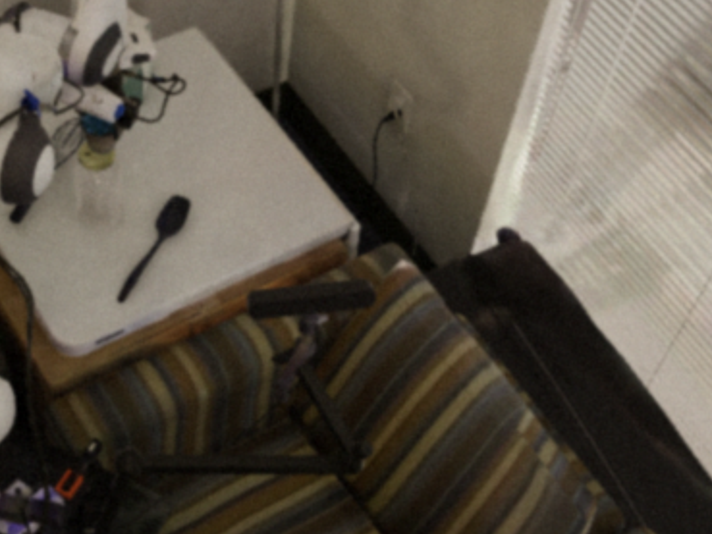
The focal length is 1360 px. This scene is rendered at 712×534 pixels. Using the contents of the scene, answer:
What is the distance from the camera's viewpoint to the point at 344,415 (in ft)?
8.133

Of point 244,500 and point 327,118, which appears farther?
point 327,118

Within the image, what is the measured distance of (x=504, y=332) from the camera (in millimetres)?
2730

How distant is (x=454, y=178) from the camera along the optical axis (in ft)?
9.851

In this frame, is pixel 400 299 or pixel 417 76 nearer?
pixel 400 299

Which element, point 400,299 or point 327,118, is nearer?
point 400,299

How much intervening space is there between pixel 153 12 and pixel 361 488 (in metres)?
1.239

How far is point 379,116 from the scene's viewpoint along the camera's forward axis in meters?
3.187

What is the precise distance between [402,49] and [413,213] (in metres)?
0.437

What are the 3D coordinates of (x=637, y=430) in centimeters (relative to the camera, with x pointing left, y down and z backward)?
(-53.4, 31.1, -261.8)

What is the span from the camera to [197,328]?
2.490 metres

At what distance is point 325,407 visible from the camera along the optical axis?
1.873m

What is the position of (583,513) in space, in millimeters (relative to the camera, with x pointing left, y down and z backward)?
(-361, 391, -2188)

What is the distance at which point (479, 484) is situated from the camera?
2297mm

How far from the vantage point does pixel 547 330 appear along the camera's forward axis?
2.733 meters

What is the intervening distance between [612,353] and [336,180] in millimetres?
1065

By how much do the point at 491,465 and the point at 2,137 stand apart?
1030 mm
